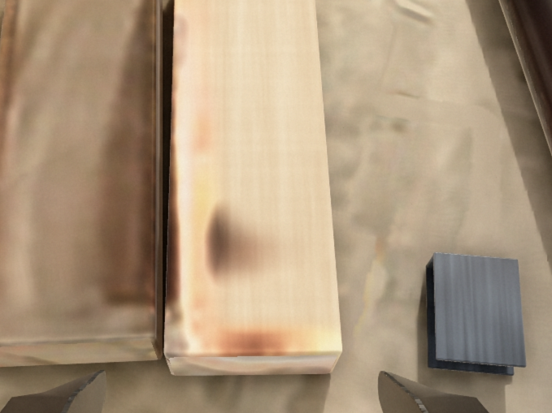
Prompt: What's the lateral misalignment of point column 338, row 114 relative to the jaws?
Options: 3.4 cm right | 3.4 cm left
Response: 3.4 cm right

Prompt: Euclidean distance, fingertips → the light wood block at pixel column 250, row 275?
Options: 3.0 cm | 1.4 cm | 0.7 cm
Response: 3.0 cm

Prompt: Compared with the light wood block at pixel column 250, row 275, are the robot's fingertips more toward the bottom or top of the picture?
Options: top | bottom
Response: bottom

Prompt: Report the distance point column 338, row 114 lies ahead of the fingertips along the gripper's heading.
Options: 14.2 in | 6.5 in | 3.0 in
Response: 3.0 in

